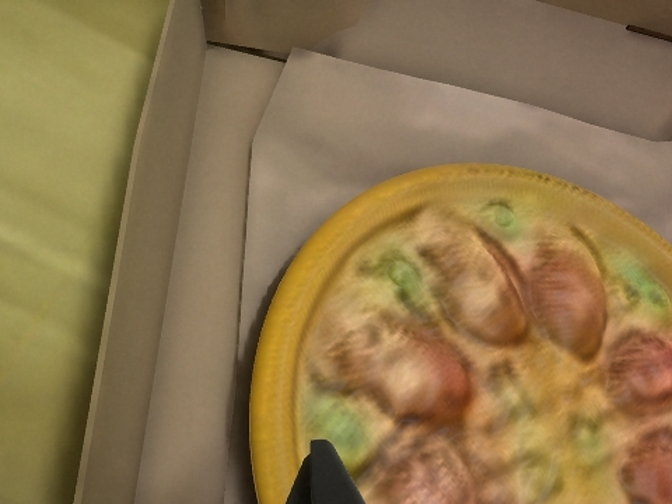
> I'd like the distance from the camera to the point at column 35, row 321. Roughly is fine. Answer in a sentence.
The point at column 35, row 321 lies at roughly 18 cm from the camera.
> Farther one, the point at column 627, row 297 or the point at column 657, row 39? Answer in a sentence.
Of the point at column 627, row 297 and the point at column 657, row 39, the one sitting further away is the point at column 657, row 39.
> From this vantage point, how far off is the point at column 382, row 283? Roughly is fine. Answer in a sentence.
From where the picture was taken, the point at column 382, row 283 is about 20 cm away.
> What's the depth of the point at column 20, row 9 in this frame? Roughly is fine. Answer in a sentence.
The distance from the camera to the point at column 20, row 9 is 22 cm.
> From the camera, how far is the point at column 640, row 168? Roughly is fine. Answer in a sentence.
The estimated depth of the point at column 640, row 168 from the camera is 27 cm.
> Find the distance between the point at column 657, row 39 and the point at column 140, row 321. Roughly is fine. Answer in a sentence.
The point at column 657, row 39 and the point at column 140, row 321 are 22 cm apart.
